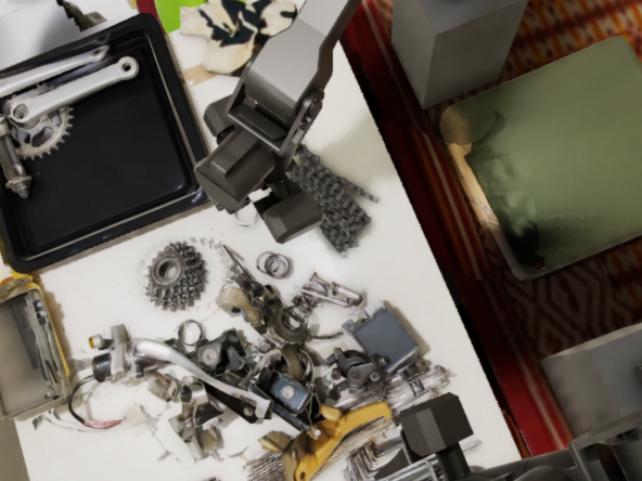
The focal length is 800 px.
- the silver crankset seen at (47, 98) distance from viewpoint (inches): 42.9
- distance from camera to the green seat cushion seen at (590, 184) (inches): 50.5
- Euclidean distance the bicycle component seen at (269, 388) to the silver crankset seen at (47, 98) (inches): 20.1
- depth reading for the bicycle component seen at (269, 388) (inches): 38.4
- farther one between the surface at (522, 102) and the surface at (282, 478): surface at (522, 102)
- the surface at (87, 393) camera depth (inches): 41.2
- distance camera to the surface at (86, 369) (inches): 41.4
